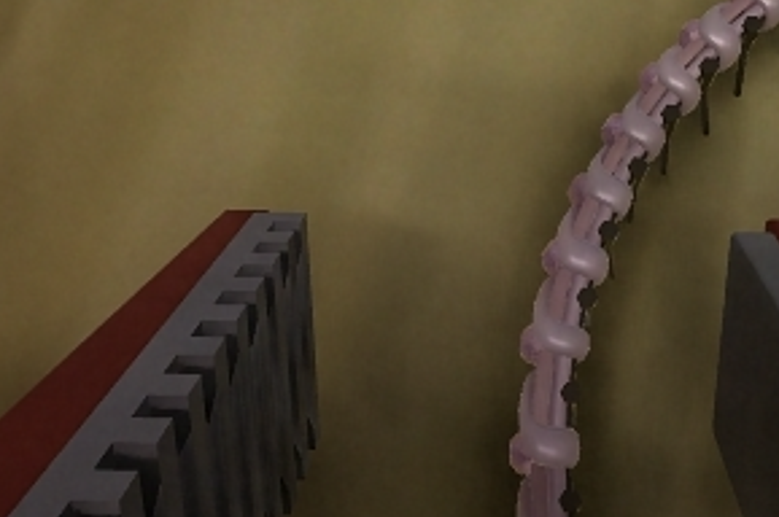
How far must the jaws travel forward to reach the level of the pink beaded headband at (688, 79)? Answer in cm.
2.5 centimeters.
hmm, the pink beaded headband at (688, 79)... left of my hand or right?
Right.
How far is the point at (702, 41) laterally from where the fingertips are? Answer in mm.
19 millimeters right.
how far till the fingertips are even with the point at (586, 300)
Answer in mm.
11 millimeters.
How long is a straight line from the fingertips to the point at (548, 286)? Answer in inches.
0.6 inches.
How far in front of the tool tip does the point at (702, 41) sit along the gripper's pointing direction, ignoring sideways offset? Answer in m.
0.029 meters.
